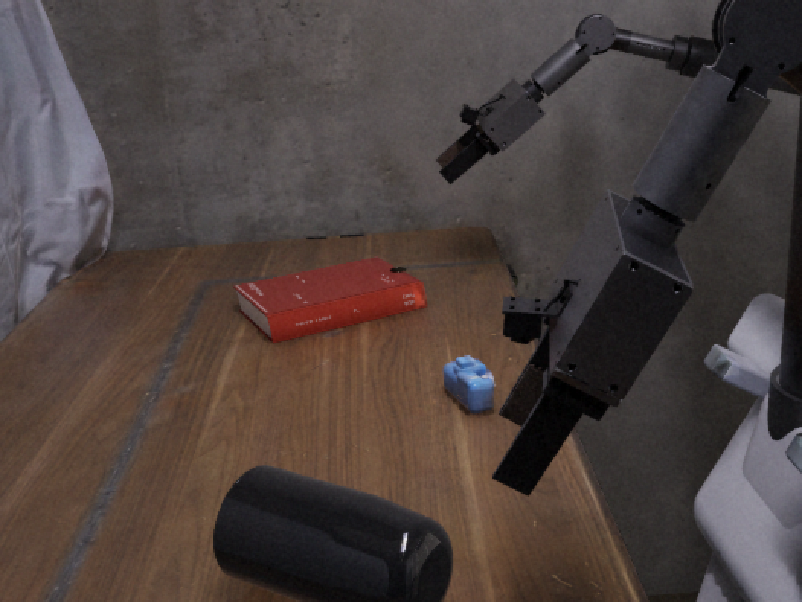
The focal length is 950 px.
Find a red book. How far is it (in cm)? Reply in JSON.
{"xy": [298, 293], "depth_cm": 135.3}
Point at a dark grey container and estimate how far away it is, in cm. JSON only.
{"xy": [374, 567], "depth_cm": 67.1}
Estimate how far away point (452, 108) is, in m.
1.706
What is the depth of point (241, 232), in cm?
176.3
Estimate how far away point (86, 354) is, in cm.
127.9
